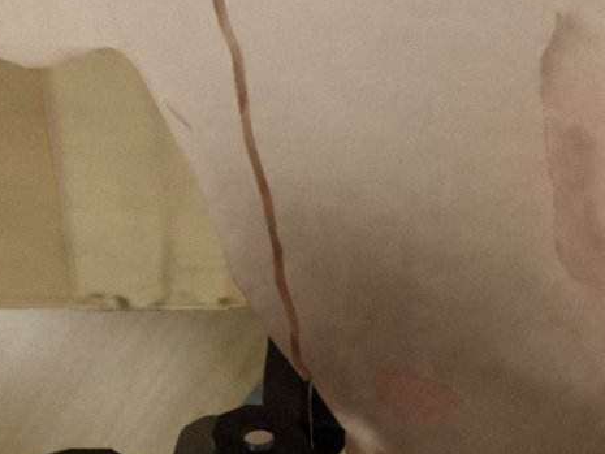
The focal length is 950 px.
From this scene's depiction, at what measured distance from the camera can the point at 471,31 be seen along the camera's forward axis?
4.62 inches

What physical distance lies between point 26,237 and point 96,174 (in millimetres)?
44

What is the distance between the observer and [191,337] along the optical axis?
73.8 cm

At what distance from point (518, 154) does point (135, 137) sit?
0.27m

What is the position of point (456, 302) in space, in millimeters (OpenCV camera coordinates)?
(19, 9, 114)

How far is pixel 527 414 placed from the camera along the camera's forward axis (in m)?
0.12

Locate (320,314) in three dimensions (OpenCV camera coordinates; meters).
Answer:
(0.002, 0.011, 0.117)

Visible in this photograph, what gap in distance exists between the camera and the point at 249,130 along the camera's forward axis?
4.78 inches

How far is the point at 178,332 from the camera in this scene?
73.5cm

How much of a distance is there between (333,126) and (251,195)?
1.3 centimetres

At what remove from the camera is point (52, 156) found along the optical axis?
0.37 metres

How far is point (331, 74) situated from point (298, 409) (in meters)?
0.05

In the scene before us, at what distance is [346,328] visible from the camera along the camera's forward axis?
115 mm

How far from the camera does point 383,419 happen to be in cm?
11.5

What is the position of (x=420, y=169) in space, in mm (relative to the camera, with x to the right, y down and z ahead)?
(14, -7, 115)

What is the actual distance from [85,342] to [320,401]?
213 mm

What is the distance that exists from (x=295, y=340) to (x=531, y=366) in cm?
3.0

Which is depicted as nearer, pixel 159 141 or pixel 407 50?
pixel 407 50

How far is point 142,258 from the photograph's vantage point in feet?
1.29
